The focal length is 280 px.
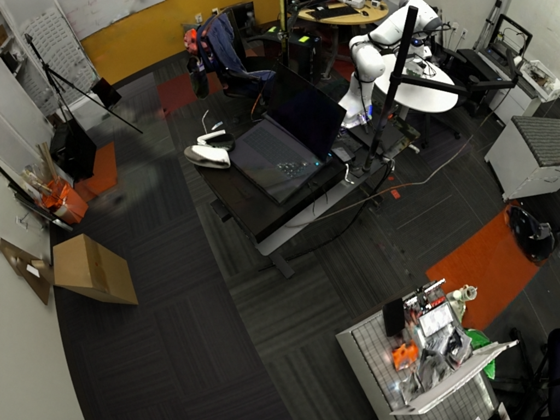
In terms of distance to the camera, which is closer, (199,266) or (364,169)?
(364,169)

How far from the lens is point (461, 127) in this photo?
2274 millimetres

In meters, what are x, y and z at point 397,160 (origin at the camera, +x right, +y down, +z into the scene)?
(0.957, -0.402, 2.132)

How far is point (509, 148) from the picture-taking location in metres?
1.703

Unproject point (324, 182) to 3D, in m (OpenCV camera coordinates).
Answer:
(0.175, -0.108, 1.111)

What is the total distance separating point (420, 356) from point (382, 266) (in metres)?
0.825

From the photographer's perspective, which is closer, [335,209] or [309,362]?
[309,362]

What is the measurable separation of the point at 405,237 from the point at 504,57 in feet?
7.051

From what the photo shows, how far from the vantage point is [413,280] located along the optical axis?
169.1cm

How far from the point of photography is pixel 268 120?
124.9cm

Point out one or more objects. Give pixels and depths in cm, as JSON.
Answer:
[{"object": "open laptop", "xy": [262, 153], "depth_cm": 116.6}, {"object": "round desk", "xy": [381, 12], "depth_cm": 206.0}, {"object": "black-white gadget", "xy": [210, 152], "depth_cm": 113.6}, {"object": "pedestal", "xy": [526, 151], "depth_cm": 151.1}]

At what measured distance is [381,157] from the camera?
1.259 m

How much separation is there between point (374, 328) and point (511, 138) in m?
1.885

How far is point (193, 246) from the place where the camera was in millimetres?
1921

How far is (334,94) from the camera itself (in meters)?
1.476

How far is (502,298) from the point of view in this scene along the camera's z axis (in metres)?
1.541

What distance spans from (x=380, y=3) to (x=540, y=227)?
2.524 metres
